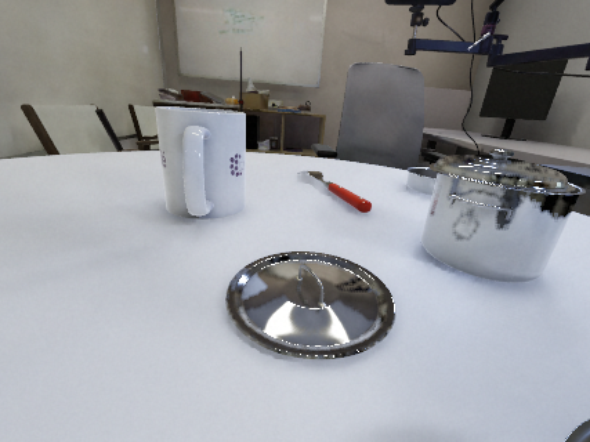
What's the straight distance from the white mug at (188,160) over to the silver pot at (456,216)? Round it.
About 20cm
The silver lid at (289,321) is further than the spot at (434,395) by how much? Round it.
About 3cm
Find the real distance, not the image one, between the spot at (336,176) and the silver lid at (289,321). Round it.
About 37cm
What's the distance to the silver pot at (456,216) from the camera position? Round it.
About 20cm
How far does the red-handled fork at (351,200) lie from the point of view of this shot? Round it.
About 33cm
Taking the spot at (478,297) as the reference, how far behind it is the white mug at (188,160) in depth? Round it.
About 3cm
